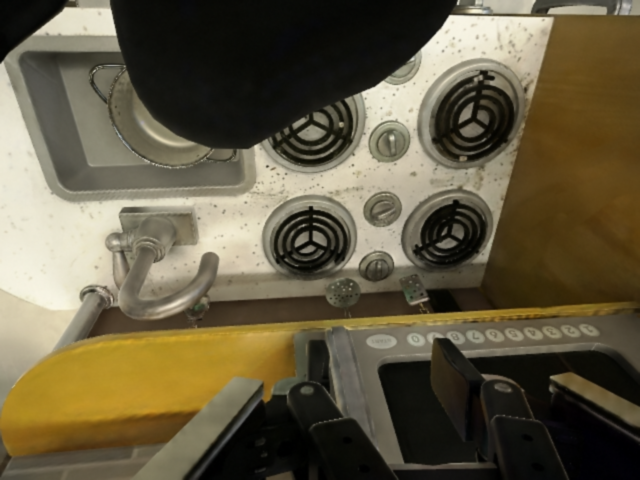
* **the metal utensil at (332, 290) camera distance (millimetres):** 530
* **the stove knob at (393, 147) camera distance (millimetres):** 489
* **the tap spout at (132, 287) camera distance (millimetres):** 397
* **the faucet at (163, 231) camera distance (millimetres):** 482
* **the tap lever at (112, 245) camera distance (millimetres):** 478
